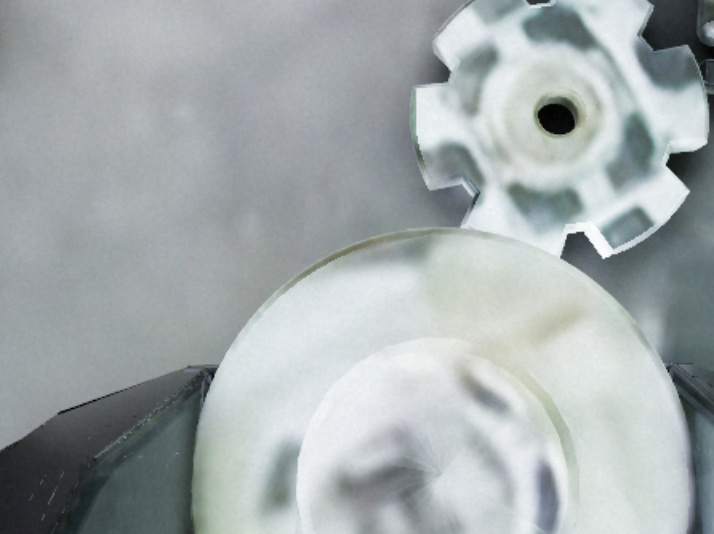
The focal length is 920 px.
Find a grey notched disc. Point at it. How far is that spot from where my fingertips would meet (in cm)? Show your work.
Where the fingertips would meet: at (440, 383), depth ≈ 9.2 cm
Grey notched disc: at (625, 117), depth ≈ 12.9 cm
Ahead = object depth - fingertip depth = 12.9 - 9.2 = 3.7 cm
Right of the fingertips ≈ 2.6 cm
Down from the fingertips ≈ -2.9 cm
Straight-line distance = √(ahead² + right² + down²) = √(3.7² + 2.6² + (-2.9)²) = 5.4 cm
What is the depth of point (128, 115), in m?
0.139
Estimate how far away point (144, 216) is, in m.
0.137
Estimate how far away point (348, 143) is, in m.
0.137
